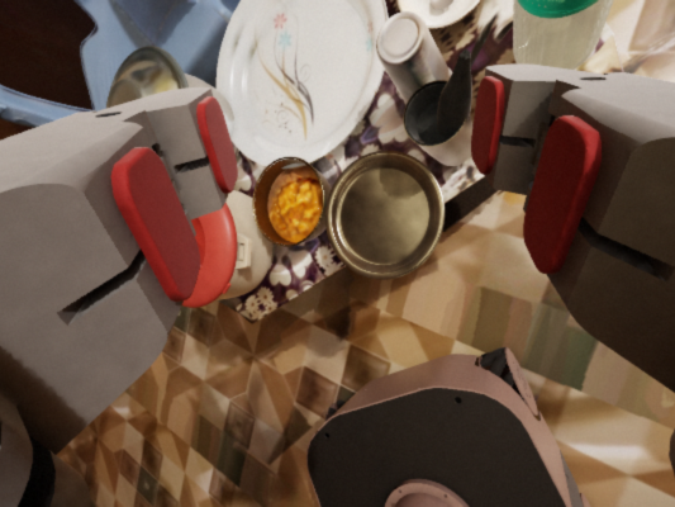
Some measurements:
Operator: distance from camera to the steel tumbler seen at (461,146)?
Robot: 31.0 cm
Operator: How far is the round metal lid seen at (375,240) from where the picture was taken?
Robot: 38.4 cm
Operator: So how far is the round metal lid seen at (375,240) from the steel tumbler seen at (461,146)?
Robot: 14.0 cm
Operator: The spot at (440,69) is how far from the camera?
Robot: 33.0 cm
Operator: Out of the spot at (485,114) and the spot at (446,12), which one is the farther away?
Robot: the spot at (446,12)
Operator: does the spot at (326,88) sit further than 30 cm away from the lens
Answer yes or no.
Robot: yes
